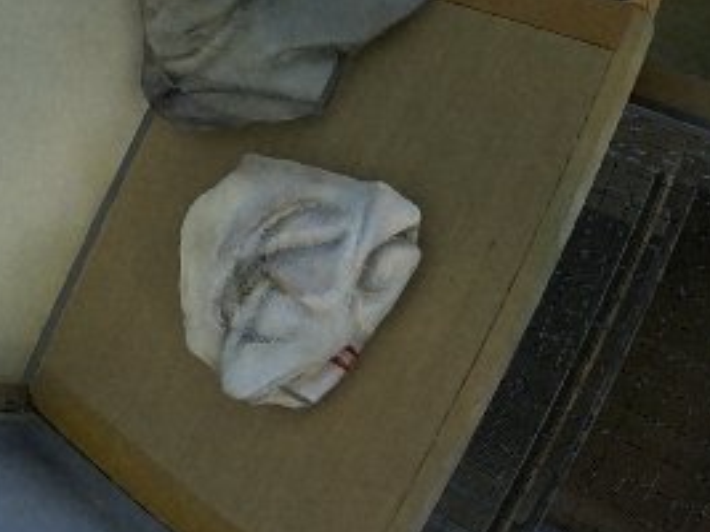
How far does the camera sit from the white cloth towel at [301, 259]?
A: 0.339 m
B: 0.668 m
B
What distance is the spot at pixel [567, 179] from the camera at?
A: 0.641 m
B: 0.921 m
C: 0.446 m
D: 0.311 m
A
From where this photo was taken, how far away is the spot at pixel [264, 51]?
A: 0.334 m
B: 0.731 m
B
